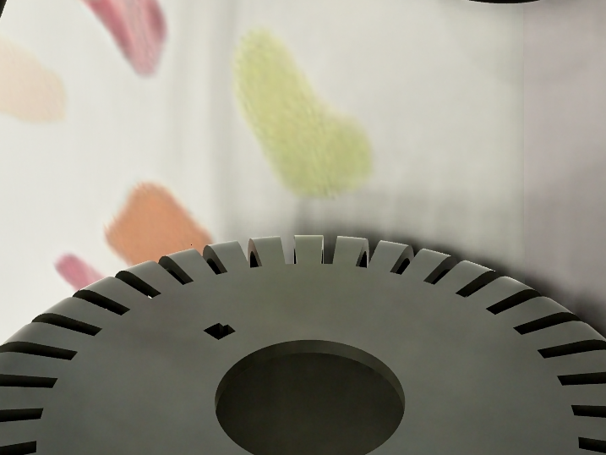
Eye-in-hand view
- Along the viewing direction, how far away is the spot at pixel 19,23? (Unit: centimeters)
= 14.7
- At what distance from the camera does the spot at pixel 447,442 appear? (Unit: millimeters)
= 84
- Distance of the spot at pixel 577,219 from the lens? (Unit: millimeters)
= 109
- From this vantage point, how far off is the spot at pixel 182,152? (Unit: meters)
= 0.143
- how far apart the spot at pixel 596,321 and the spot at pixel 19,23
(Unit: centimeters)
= 11.3
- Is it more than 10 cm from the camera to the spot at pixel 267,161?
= Yes
